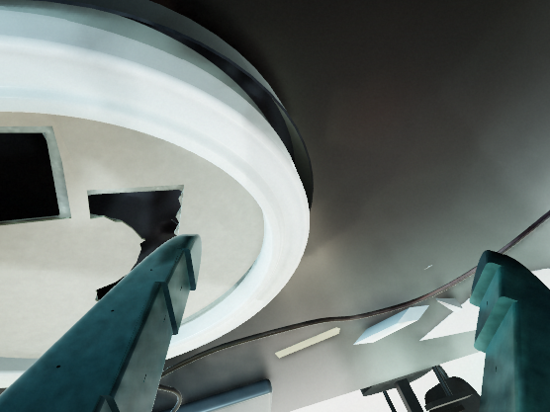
Need depth of the small white slab at <367, 336> from the camera. Use cm. 34.7 cm.
What depth does the camera see the point at <543, 248> at in cm? 34.0 cm.
what depth is the point at <319, 20> at
Use cm. 11.2 cm.
Estimate how far from the lens the point at <335, 240> is. Use cm. 21.6 cm.
Determine whether the point at <229, 128> is located at a distance greater than 4 cm from the camera. Return a boolean. True
Please report the distance between the lens and the point at <317, 228>. Use cm. 20.0 cm.
Find the depth of the point at <80, 173>. Use cm. 10.3 cm.
The point at <484, 5> — depth in cm? 12.7 cm.
